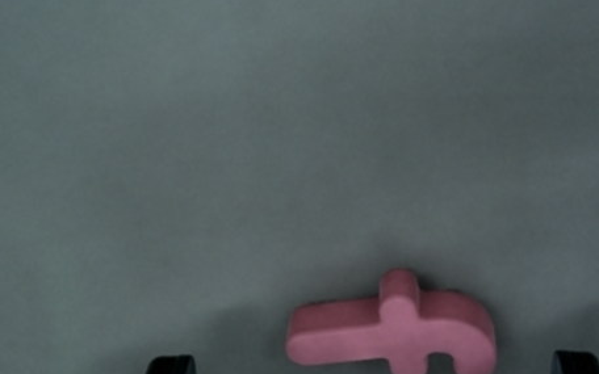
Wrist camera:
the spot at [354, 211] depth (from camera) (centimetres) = 14.6
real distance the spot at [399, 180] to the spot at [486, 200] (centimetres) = 1.4
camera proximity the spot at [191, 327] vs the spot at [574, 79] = spot at [574, 79]
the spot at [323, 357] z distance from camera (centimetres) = 15.0
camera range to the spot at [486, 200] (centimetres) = 14.3
